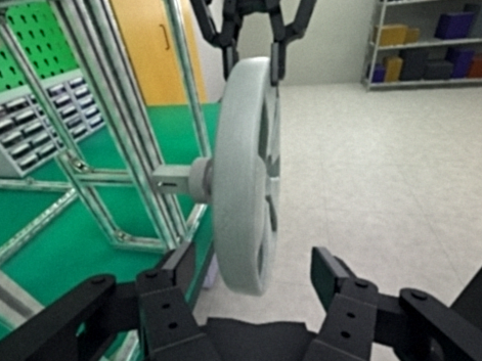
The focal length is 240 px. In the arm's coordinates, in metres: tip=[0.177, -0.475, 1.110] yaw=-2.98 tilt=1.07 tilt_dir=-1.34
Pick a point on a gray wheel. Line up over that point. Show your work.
Gray wheel: pixel (251, 170)
Spot straight below the gripper: below the image
Gap right in the image ≈ 0.000 m
Gap up in the image ≈ 0.066 m
Image right, in the arm's axes = (cos(yaw), sin(yaw)) = (cos(-2.98), sin(-2.98)) = (-0.987, -0.161)
Image up, in the arm's axes = (-sin(yaw), cos(yaw)) = (0.161, -0.987)
Move = gap right × image right + gap up × image up = 0.000 × (-0.987, -0.161) + 0.066 × (0.161, -0.987) = (0.011, -0.065) m
Target = tip + move = (0.177, -0.475) + (0.011, -0.065) = (0.188, -0.540) m
Length of the move = √(0.011² + (-0.065)²) = 0.066 m
Already lined up (within 0.02 m)? 0.066 ≥ 0.02, so no
